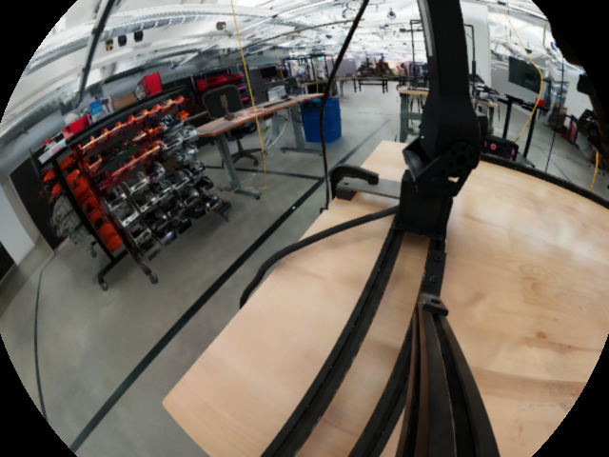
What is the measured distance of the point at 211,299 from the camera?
1.259m

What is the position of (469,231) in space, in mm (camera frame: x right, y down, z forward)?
(246, 5, 267)

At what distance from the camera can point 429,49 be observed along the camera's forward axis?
5.70 inches

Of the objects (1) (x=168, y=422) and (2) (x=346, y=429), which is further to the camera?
(1) (x=168, y=422)

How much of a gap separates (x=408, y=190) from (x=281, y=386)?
24.8cm

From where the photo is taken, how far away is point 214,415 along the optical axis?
0.460 ft

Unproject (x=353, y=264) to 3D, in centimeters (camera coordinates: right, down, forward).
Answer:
(6.0, 4.3, 26.3)

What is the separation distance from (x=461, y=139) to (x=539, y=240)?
259mm

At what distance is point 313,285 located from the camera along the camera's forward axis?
0.249 m

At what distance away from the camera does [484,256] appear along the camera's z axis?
0.228 metres

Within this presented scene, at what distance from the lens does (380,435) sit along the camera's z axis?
0.106 metres

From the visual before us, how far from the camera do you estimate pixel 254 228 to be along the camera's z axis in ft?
5.804

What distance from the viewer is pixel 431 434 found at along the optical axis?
26 mm

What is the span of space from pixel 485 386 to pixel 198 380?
277 mm

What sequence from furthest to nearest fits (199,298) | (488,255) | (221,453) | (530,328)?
(199,298), (488,255), (530,328), (221,453)

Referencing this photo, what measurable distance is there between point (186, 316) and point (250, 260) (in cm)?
58.4

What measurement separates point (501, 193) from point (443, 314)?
38.6cm

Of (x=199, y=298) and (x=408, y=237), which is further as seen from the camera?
(x=199, y=298)

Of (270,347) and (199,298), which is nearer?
(270,347)

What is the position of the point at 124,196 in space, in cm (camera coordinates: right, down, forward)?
(-115.4, -20.4, 108.3)

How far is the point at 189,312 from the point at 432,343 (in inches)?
56.44

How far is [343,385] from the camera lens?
157mm

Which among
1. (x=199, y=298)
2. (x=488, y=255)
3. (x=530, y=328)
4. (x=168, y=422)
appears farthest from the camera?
(x=199, y=298)
